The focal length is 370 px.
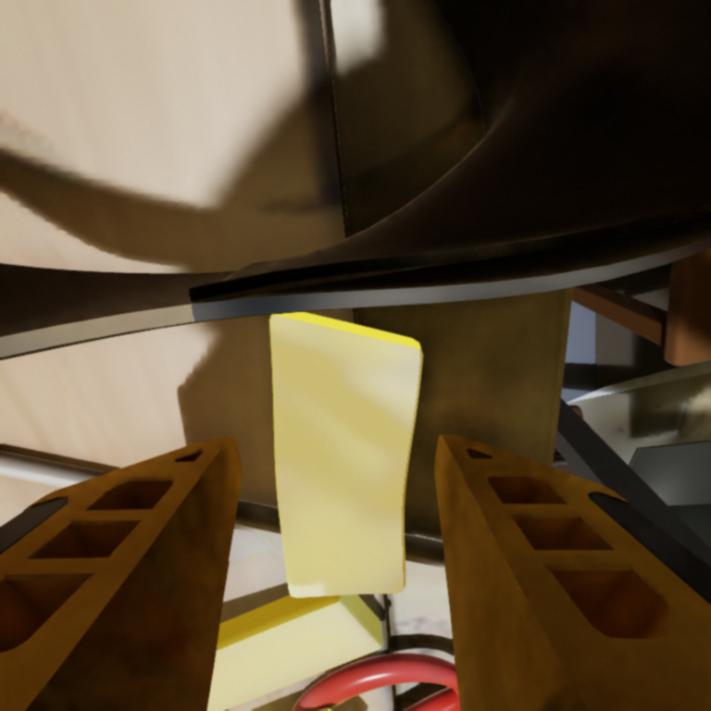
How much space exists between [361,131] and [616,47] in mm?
44

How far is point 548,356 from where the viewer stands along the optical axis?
0.091 m

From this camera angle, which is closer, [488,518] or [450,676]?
[488,518]

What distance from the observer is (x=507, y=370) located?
9.3cm

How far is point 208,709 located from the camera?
0.399 ft

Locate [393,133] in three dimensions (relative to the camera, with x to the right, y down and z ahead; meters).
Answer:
(0.008, -0.043, 0.072)

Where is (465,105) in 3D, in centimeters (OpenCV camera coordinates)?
(2.1, -4.8, 7.0)

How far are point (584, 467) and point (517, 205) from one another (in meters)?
0.551

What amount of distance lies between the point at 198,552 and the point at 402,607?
97 mm

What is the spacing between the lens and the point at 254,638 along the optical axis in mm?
109

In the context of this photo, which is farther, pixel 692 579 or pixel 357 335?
pixel 357 335

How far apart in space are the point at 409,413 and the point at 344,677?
0.120m

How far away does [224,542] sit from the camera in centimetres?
8.3

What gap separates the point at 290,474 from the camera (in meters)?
0.086

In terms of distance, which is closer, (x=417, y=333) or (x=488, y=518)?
(x=488, y=518)

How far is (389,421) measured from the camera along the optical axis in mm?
82

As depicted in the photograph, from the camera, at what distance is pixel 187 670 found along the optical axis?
62 millimetres
